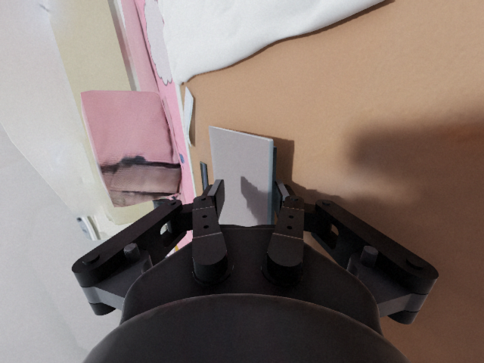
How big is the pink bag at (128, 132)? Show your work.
True size ≈ 33.2 cm
Edges: (117, 90), (148, 201)
Size in pixels = √((148 − 117)² + (201 − 90)²) = 115 px
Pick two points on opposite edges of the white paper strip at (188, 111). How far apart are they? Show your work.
True size ≈ 10.9 cm
Edges: (187, 140), (189, 90)
Size in pixels = √((189 − 187)² + (140 − 90)²) = 50 px
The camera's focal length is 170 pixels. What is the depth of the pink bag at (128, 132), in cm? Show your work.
Depth = focal length × true size ÷ size in pixels = 170 × 33.2 ÷ 115 = 49.1 cm
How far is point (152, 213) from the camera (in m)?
0.098
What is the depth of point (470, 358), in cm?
8.1
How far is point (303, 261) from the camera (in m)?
0.065
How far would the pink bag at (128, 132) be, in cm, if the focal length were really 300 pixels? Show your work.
Depth = focal length × true size ÷ size in pixels = 300 × 33.2 ÷ 115 = 86.6 cm
